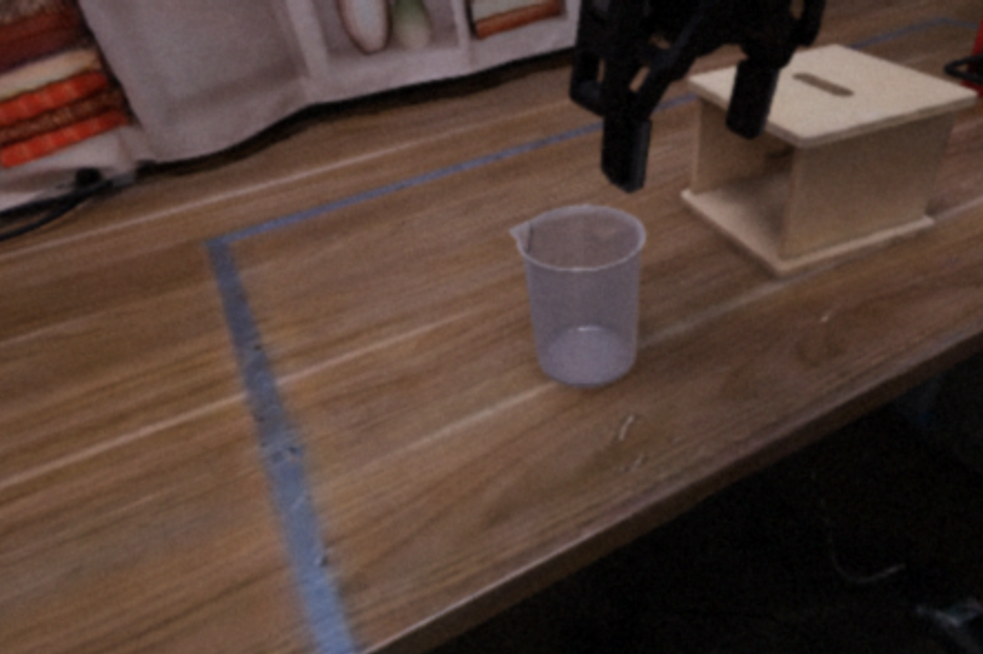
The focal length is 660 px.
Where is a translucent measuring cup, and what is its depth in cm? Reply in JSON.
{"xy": [600, 349], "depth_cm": 40.2}
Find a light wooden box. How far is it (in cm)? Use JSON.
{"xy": [868, 156], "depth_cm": 47.2}
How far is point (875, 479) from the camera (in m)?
1.404
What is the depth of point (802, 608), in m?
1.201
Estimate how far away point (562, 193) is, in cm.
64.2
